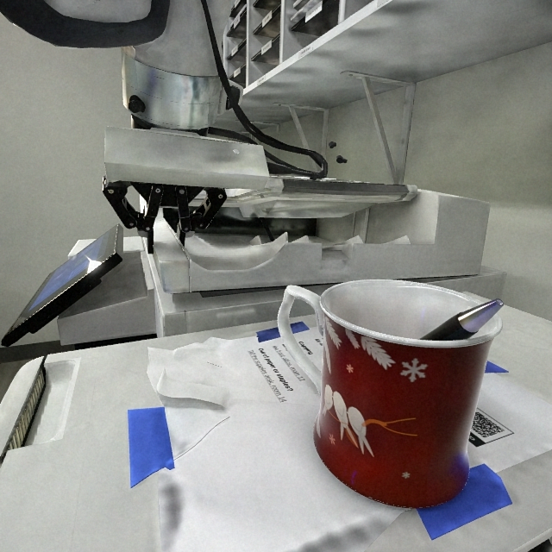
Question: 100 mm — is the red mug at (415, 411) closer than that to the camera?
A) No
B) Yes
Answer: A

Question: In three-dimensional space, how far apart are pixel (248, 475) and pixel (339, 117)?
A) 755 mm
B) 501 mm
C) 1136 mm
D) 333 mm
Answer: C

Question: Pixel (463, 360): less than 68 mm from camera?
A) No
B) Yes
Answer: A

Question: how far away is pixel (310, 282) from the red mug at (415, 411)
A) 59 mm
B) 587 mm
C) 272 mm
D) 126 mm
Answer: C

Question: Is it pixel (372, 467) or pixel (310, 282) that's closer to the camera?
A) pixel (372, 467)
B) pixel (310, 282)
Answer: A

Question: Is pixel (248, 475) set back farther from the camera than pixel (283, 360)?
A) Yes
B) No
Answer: B

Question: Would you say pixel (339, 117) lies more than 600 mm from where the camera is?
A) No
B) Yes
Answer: B

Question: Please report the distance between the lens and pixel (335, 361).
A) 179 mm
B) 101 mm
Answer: A

